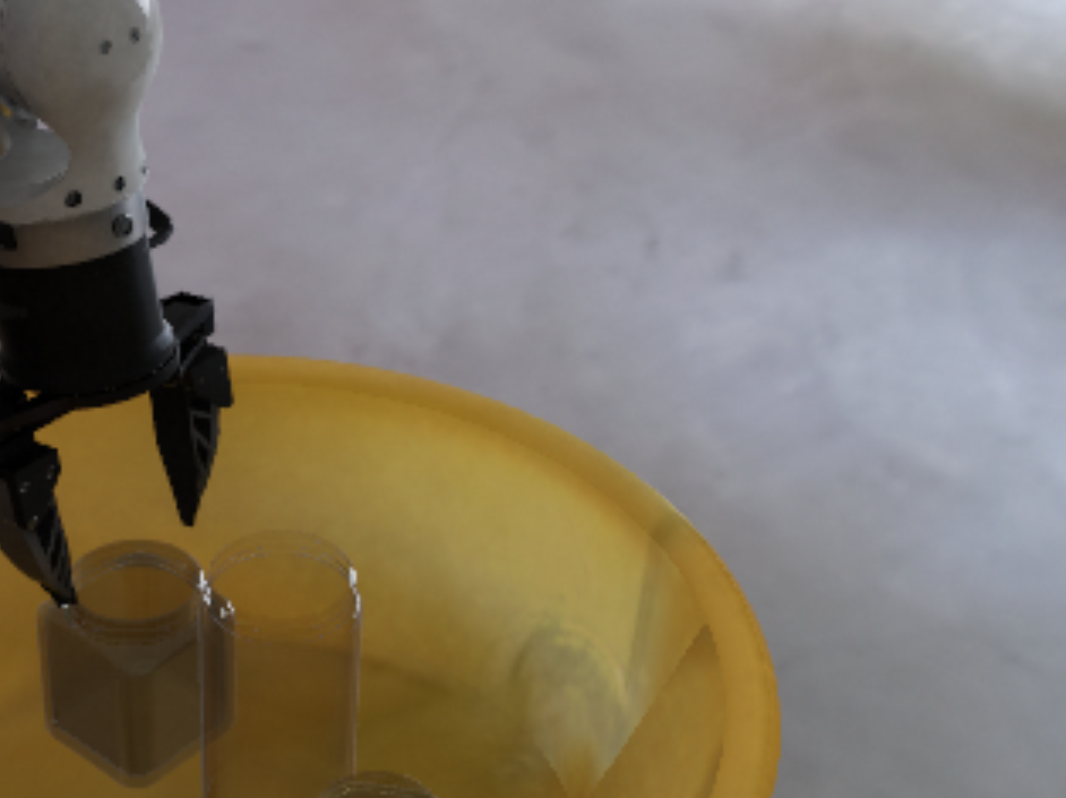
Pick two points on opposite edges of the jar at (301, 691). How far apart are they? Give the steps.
Real size: about 7.3 cm
Opposite edges: (200, 691), (359, 691)
Size in pixels = 359 - 200 = 159 px
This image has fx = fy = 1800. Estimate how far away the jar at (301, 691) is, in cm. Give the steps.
Distance from the camera = focal length * real size / size in pixels = 1800 * 7.3 / 159 = 82.6 cm
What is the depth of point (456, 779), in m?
0.935
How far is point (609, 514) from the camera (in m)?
0.925
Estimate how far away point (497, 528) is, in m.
0.967
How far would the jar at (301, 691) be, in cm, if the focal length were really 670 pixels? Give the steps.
Distance from the camera = focal length * real size / size in pixels = 670 * 7.3 / 159 = 30.8 cm
